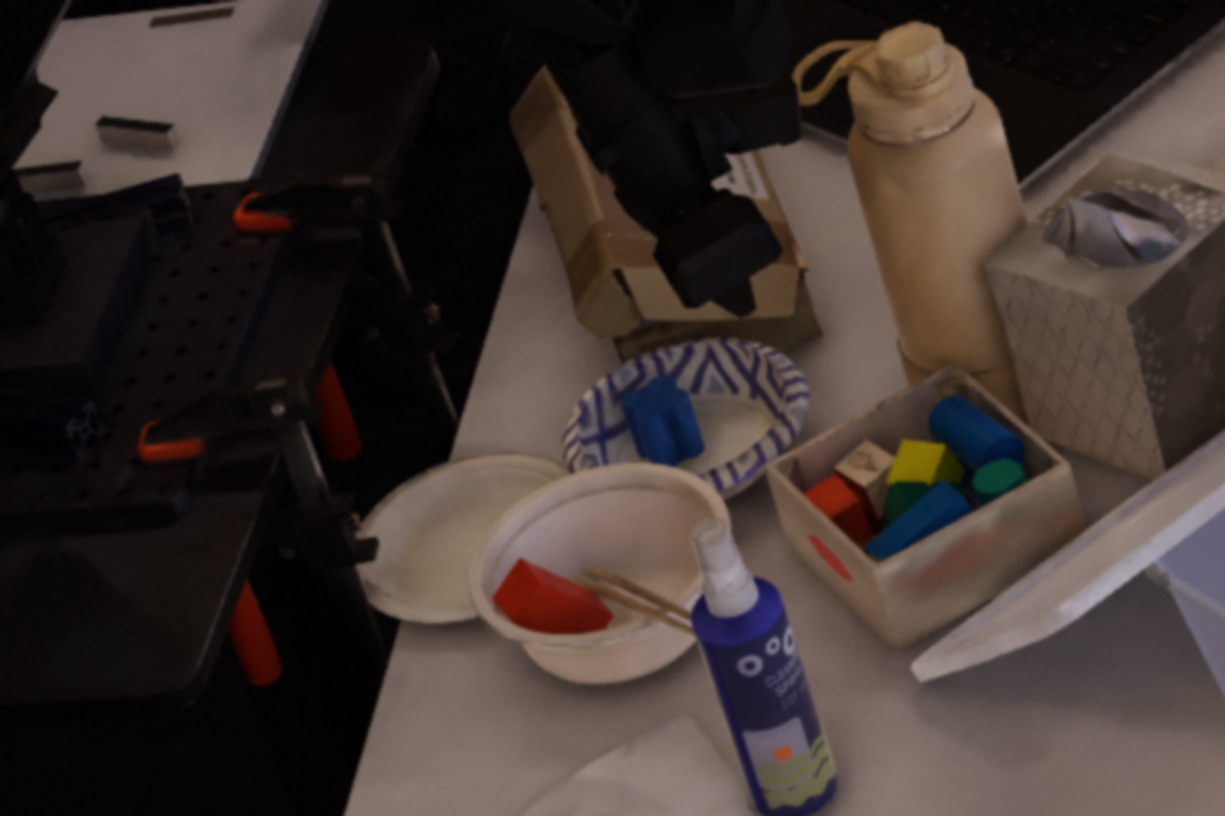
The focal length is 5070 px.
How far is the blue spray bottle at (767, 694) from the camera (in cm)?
269.7
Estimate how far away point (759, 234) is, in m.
2.723
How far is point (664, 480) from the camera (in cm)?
294.2
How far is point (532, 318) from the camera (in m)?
3.200
